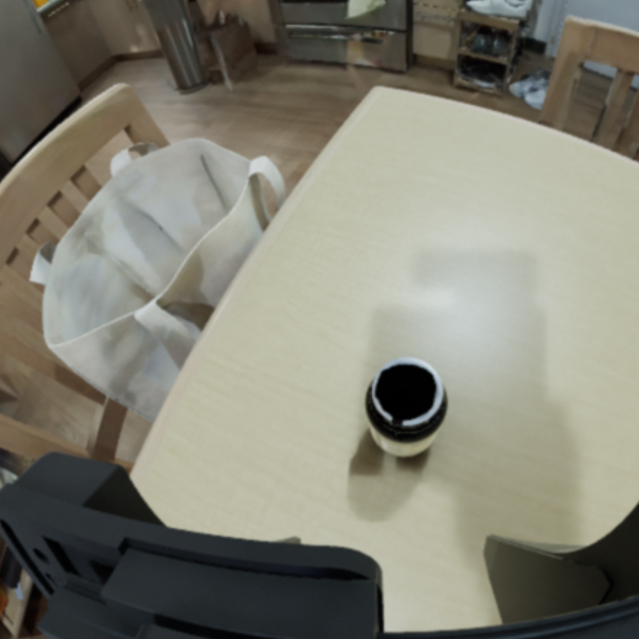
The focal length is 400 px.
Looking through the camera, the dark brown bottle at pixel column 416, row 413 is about 0.268 metres away.
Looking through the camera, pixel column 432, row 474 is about 0.250 metres away.
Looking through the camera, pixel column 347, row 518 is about 0.247 metres away.
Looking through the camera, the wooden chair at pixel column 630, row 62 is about 0.371 metres away.
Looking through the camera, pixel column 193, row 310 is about 0.387 metres away.
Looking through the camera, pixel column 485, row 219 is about 0.339 metres away.
